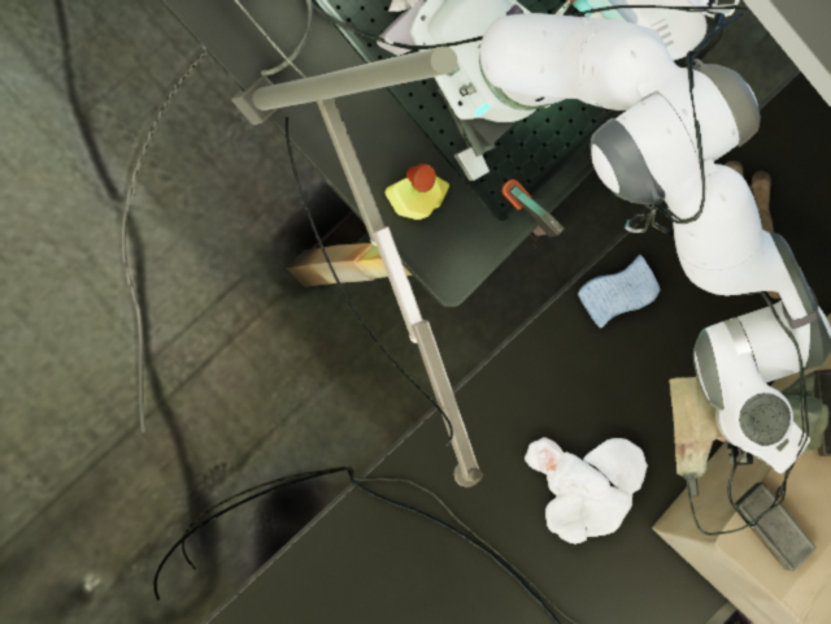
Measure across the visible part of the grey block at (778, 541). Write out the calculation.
Physical size ≈ 5.6 cm
Opposite edges: (768, 550), (798, 526)
Size in the image = sqrt((798 - 768)^2 + (550 - 526)^2) = 38 px
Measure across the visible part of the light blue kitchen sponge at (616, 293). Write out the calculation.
Physical size ≈ 11.8 cm
Opposite edges: (586, 309), (653, 274)
Size in the image = sqrt((653 - 586)^2 + (309 - 274)^2) = 76 px
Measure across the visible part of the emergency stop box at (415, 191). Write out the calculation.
Physical size ≈ 6.2 cm
Opposite edges: (404, 178), (433, 210)
Size in the image = sqrt((433 - 404)^2 + (210 - 178)^2) = 43 px
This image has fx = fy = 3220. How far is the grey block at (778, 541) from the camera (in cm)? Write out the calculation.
Distance from the camera = focal length * physical size / size in the image = 3220 * 5.6 / 38 = 474.5 cm
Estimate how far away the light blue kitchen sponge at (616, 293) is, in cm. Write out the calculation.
Distance from the camera = focal length * physical size / size in the image = 3220 * 11.8 / 76 = 499.9 cm
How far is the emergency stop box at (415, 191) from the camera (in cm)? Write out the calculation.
Distance from the camera = focal length * physical size / size in the image = 3220 * 6.2 / 43 = 464.3 cm
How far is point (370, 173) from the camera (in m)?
4.657
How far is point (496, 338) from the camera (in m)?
5.599
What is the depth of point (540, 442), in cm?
481.5
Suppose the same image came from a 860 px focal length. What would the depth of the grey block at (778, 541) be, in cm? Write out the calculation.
Distance from the camera = focal length * physical size / size in the image = 860 * 5.6 / 38 = 126.7 cm
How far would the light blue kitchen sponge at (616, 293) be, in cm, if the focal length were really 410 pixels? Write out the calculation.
Distance from the camera = focal length * physical size / size in the image = 410 * 11.8 / 76 = 63.7 cm
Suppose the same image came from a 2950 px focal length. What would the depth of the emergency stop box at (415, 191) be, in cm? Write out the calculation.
Distance from the camera = focal length * physical size / size in the image = 2950 * 6.2 / 43 = 425.3 cm
